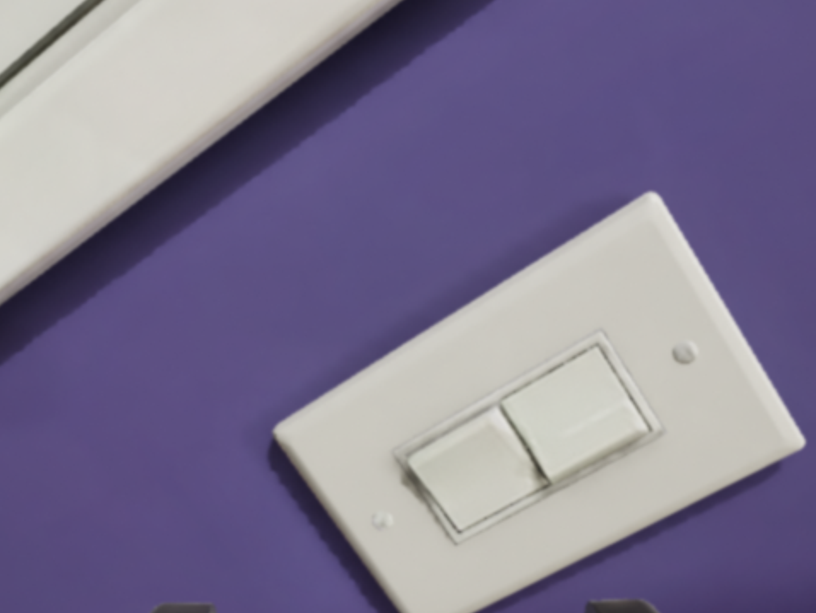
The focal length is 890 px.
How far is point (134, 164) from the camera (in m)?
0.233
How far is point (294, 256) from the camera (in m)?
0.253
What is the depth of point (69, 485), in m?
0.287
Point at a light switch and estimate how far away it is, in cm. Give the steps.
Location: (378, 414)
Opposite edges: (350, 544), (731, 315)
Size in pixels = √((731 − 350)² + (544 − 315)²) = 445 px
True size ≈ 12.4 cm
Depth = focal length × true size ÷ size in pixels = 890 × 12.4 ÷ 445 = 24.8 cm
